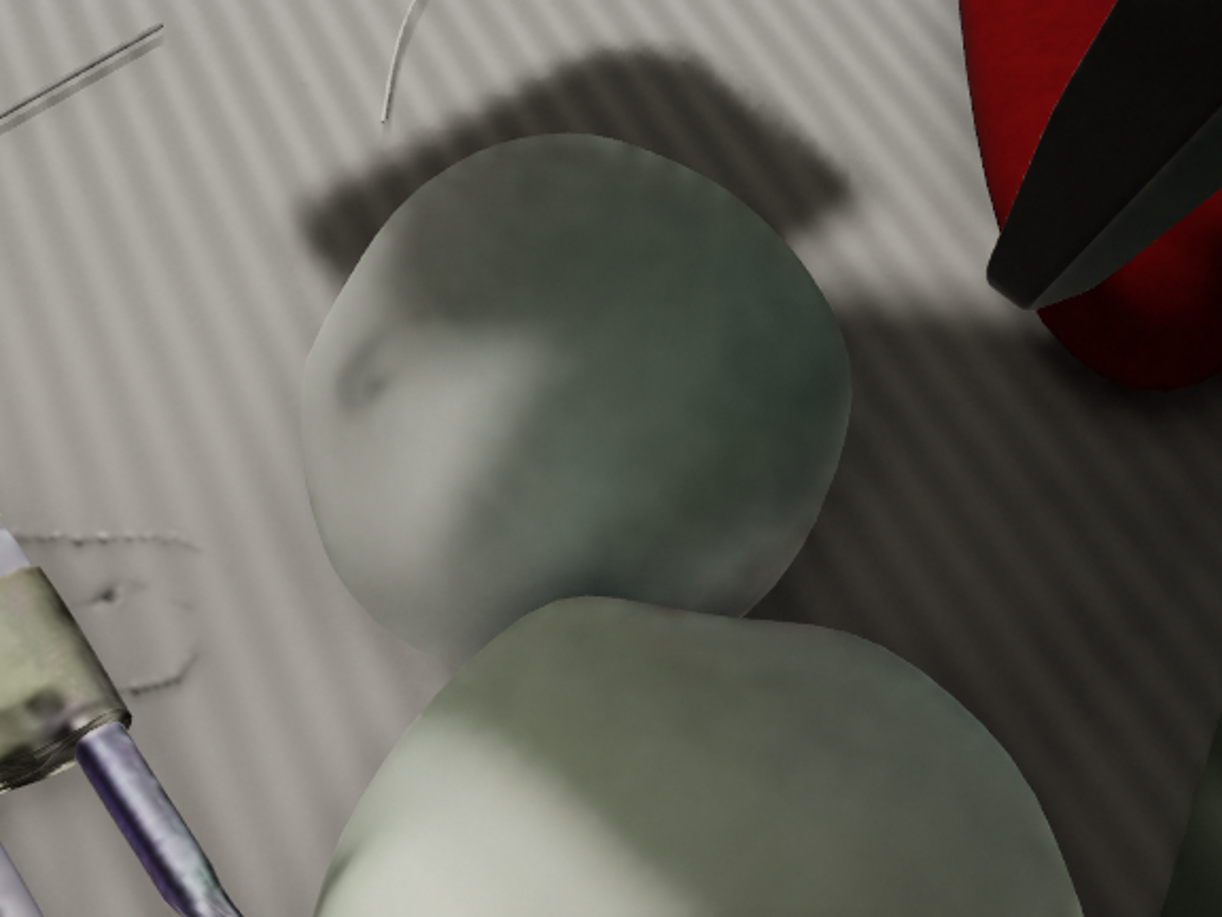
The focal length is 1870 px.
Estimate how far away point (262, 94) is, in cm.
26.2
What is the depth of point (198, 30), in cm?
27.1
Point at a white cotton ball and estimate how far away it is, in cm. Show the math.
Location: (601, 448)
Edges: (301, 437), (844, 338)
Size in the image = √((844 - 301)² + (437 - 338)²) = 552 px
Physical size ≈ 5.5 cm
Distance from the camera = focal length × physical size / size in the image = 1870 × 5.5 / 552 = 18.6 cm
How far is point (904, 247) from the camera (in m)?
0.249
